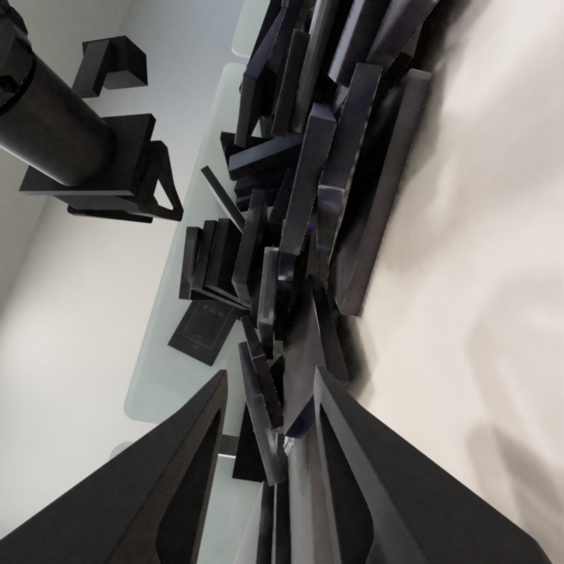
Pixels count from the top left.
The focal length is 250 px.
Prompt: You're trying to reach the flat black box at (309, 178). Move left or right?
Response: Right, as far as I can tell.

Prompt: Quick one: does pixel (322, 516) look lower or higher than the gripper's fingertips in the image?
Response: In the image, pixel (322, 516) appears lower than the gripper's fingertips.

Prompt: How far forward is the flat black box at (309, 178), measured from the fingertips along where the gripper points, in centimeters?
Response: Roughly 9.8 cm.

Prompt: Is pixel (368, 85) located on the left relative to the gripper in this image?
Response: no

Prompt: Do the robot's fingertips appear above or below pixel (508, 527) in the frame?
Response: The robot's fingertips appear above pixel (508, 527) in the frame.

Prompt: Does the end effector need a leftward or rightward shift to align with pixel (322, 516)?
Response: Hmm, right.

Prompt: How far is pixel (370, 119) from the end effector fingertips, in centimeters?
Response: The fingertips are 26.0 cm from pixel (370, 119).

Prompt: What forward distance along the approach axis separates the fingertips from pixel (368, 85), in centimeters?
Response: It's 12.2 cm.

